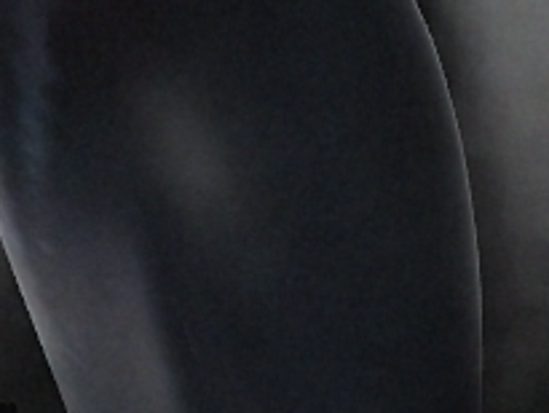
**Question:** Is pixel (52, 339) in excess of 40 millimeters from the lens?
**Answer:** yes

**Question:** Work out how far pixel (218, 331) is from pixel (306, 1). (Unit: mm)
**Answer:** 17 millimeters

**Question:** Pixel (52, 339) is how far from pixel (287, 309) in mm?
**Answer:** 14 millimeters

